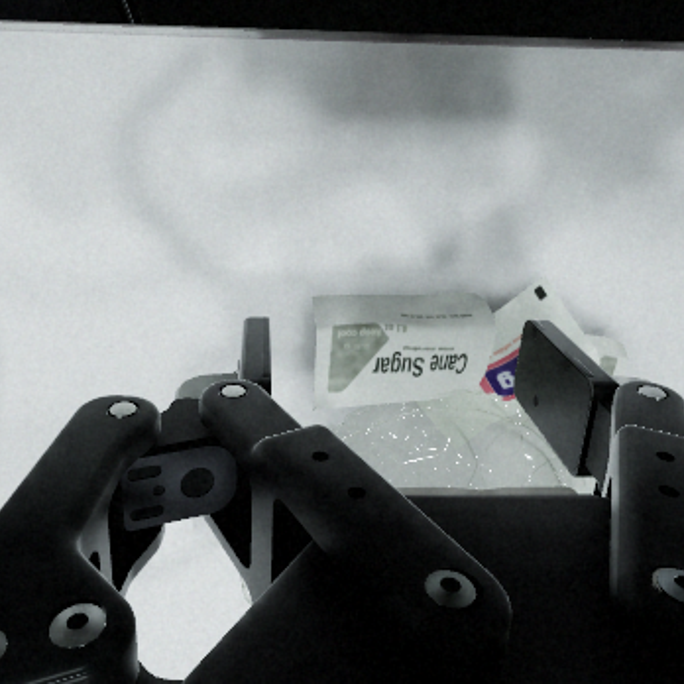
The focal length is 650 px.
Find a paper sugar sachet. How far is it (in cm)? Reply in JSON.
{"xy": [352, 341], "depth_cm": 19.0}
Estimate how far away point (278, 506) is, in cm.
9.3
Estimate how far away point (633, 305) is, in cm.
21.4
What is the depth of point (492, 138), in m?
0.19
